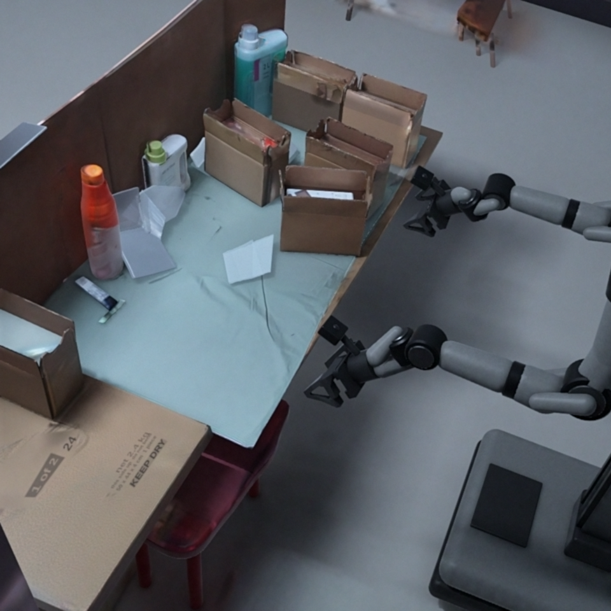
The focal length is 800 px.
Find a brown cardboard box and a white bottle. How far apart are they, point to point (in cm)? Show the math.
Brown cardboard box: pixel (334, 232), depth ≈ 203.8 cm
White bottle: pixel (158, 173), depth ≈ 202.2 cm
Gap across the image ≈ 46.5 cm
Depth gap = 203.8 - 202.2 = 1.6 cm
Straight-line distance = sqrt(gap across the image^2 + depth gap^2) = sqrt(46.5^2 + 1.6^2) = 46.5 cm
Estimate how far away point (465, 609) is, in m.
2.010
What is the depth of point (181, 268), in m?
1.984
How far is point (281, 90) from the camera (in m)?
2.365
